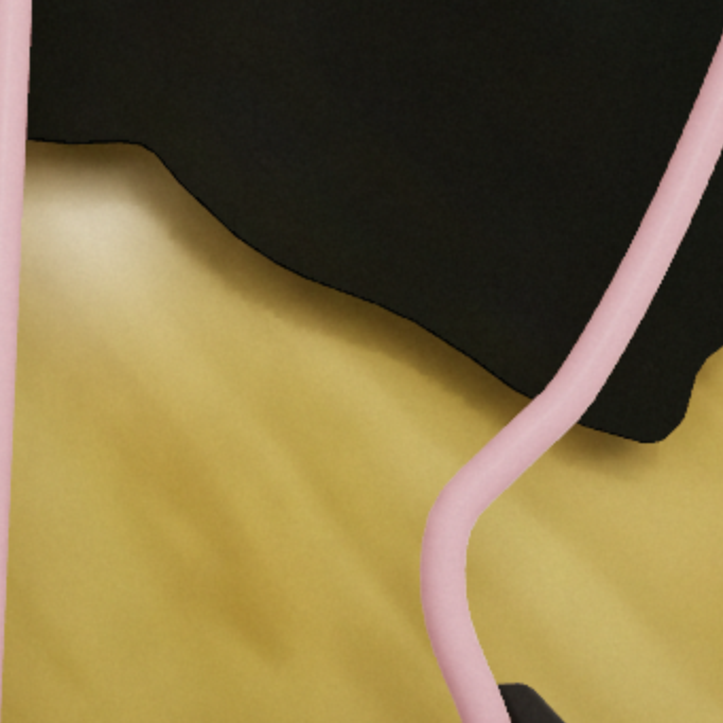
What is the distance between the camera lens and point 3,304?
0.102 metres

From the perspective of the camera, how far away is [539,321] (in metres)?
0.180

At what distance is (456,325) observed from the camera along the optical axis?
17.7 cm

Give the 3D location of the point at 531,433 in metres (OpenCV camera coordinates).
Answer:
(0.014, 0.006, 0.103)

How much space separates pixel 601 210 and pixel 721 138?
0.073m

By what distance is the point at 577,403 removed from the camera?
10.4 cm

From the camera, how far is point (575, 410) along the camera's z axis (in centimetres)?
10.4

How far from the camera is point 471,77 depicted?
0.182 meters

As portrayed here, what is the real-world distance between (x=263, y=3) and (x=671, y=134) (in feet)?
0.215

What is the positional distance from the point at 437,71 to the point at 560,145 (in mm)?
22

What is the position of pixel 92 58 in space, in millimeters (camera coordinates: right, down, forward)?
(-39, -44, 169)

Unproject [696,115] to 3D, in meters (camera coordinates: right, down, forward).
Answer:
(0.030, -0.022, 0.111)

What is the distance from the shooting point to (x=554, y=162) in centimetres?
18.2

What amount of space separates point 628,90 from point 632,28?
1.1 centimetres

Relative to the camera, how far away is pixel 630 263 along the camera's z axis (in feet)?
0.352

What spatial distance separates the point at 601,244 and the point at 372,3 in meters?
0.050

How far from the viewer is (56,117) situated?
16.7 centimetres
